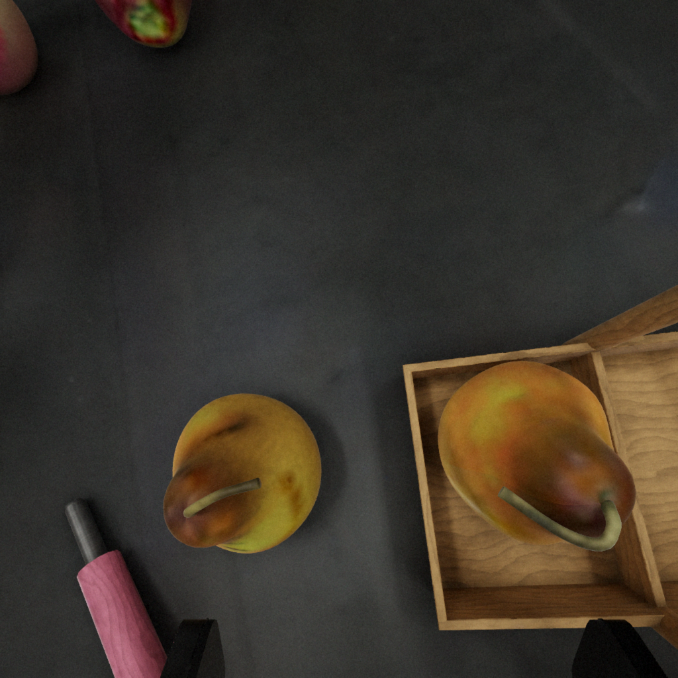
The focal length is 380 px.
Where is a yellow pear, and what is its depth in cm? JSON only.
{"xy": [250, 472], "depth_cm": 16.0}
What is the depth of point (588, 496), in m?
0.112
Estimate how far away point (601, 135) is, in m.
0.234
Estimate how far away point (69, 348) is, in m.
0.270
